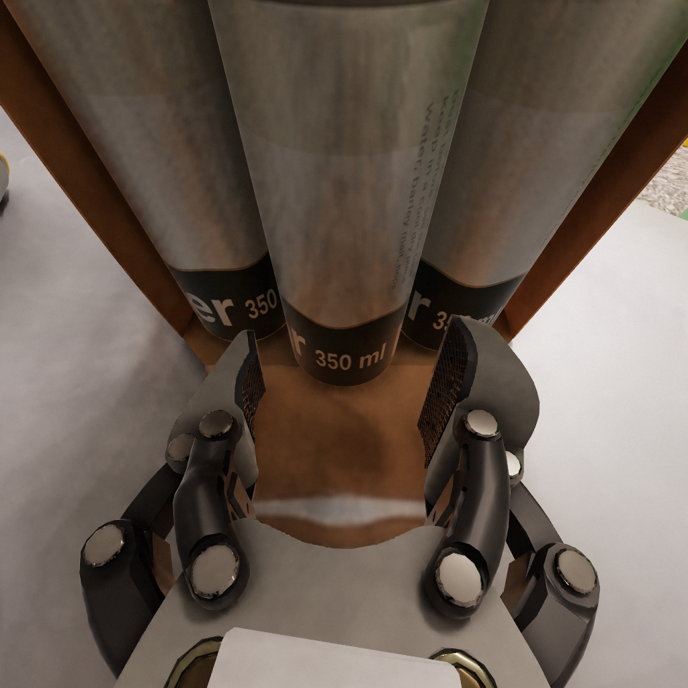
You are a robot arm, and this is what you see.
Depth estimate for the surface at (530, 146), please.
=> 3.4in
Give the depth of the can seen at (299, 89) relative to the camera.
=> 2.3in
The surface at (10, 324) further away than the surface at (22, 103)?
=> yes
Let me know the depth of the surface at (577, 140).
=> 3.4in
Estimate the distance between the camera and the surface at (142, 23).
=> 2.8in
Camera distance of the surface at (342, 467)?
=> 5.7in
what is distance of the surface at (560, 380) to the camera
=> 7.1in
